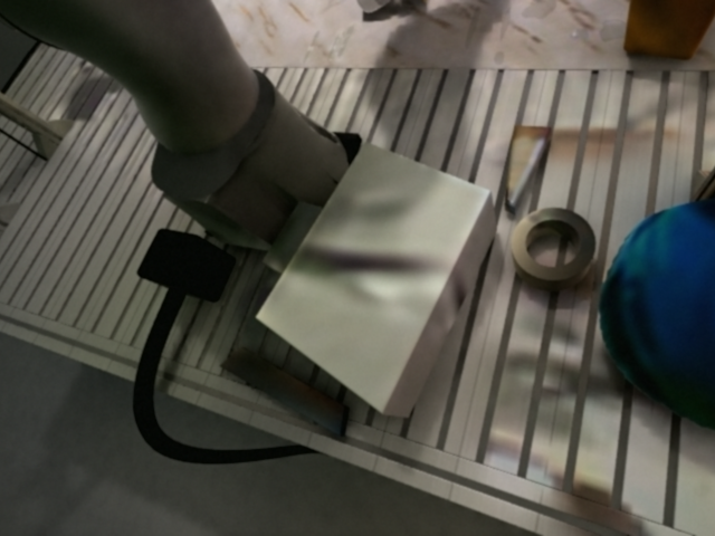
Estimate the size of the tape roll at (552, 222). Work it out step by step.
True size ≈ 9.9 cm
Opposite edges: (554, 207), (554, 291)
Size in the image = 291 - 207 = 84 px
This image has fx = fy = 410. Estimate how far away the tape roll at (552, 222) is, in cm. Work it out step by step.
Distance = focal length × true size / size in the image = 410 × 9.9 / 84 = 48.3 cm
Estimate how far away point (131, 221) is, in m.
0.728
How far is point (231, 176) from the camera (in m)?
0.492
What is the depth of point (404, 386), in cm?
42.0
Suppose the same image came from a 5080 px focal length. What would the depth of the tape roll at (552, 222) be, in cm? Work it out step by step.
Distance = focal length × true size / size in the image = 5080 × 9.9 / 84 = 598.7 cm
